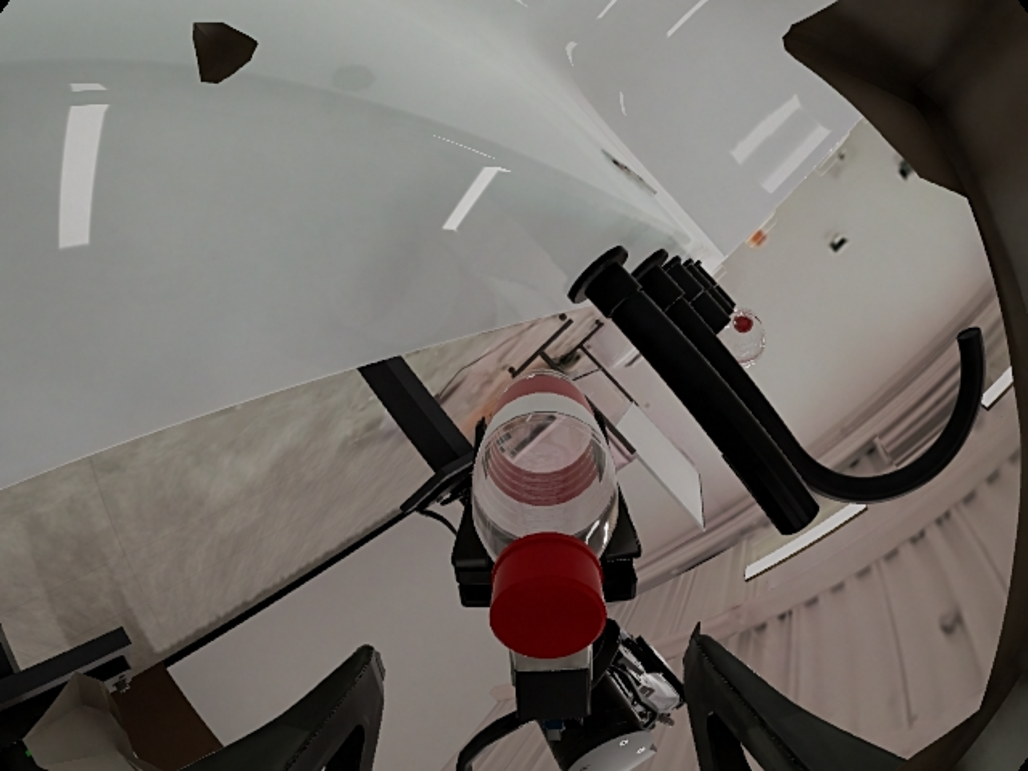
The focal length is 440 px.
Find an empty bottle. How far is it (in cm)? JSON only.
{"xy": [548, 487], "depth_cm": 13.8}
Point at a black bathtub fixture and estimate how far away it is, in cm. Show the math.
Pixel: (615, 286)
Edge pixels: (589, 266), (623, 301)
Size in the image = √((623 - 589)² + (301 - 266)²) = 49 px
True size ≈ 2.7 cm
Depth = focal length × true size / size in the image = 440 × 2.7 / 49 = 24.2 cm
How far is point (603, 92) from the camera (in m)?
0.784
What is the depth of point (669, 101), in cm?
80.2
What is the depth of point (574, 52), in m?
0.680
